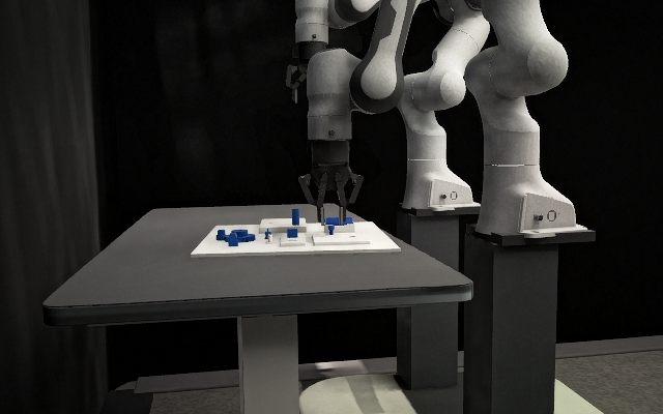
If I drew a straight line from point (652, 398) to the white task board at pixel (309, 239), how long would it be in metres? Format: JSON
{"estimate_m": 1.84}
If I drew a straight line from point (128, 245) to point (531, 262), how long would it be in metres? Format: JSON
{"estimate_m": 0.82}
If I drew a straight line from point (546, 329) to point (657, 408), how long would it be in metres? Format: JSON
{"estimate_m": 1.39}
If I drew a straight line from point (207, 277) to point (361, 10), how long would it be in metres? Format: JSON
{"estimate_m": 0.93}
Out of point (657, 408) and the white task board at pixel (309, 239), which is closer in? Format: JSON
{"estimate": "white task board at pixel (309, 239)"}
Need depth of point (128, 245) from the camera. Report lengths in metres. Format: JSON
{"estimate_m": 1.22}
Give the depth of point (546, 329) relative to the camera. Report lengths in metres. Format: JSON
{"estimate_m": 1.22}
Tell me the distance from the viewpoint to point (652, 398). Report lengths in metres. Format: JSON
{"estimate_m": 2.34}
